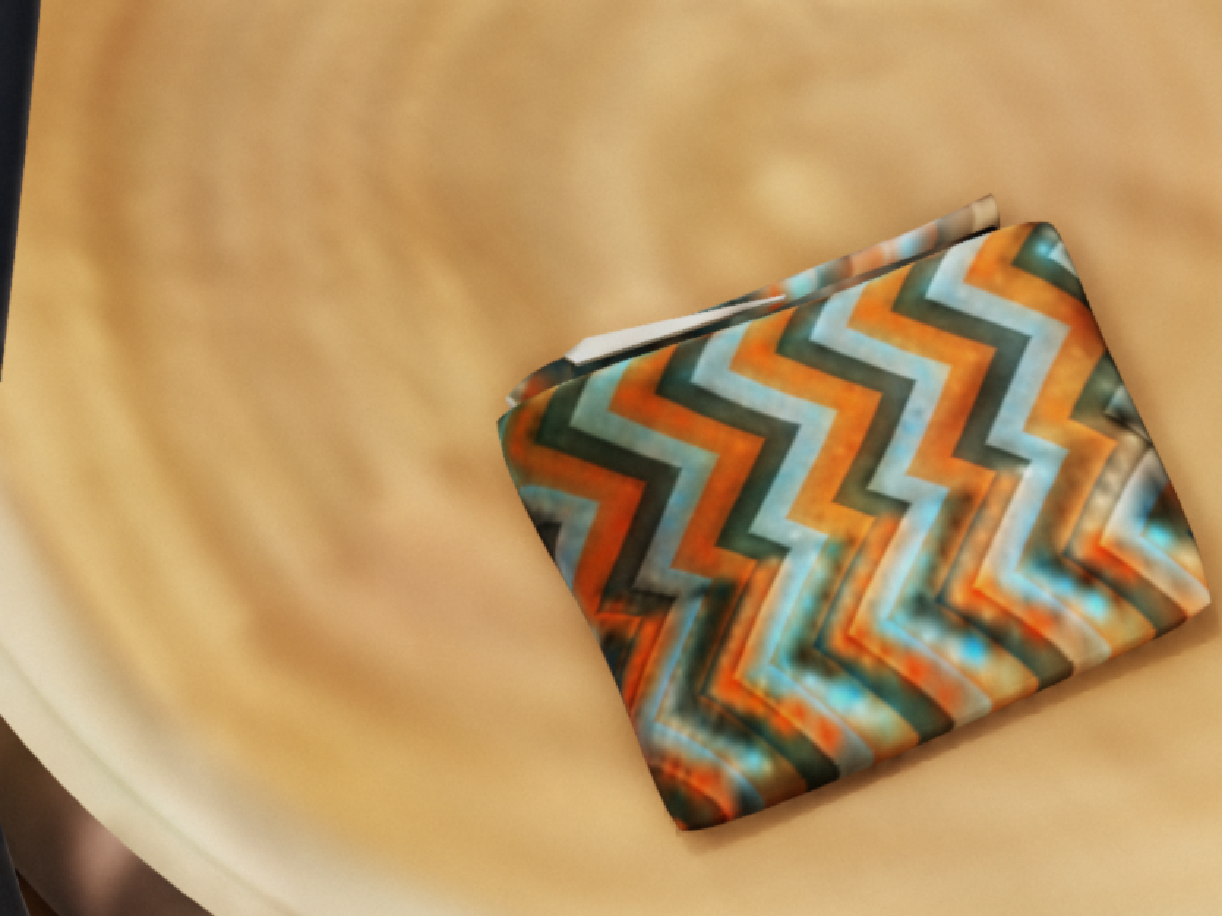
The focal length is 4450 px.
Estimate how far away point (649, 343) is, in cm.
74.2
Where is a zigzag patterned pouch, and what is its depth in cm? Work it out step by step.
Position in the image: (997, 549)
Edges: (584, 617), (1120, 377)
Size in pixels = √((1120 − 584)² + (617 − 377)²) = 587 px
Real size ≈ 10.1 cm
Depth = focal length × real size ÷ size in pixels = 4450 × 10.1 ÷ 587 = 76.6 cm
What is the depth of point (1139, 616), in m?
0.738
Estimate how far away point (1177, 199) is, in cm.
78.1
